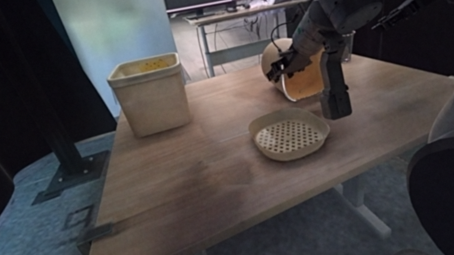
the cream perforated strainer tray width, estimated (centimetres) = 14
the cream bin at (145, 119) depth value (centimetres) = 54
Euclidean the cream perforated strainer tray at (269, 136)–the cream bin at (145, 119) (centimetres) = 29
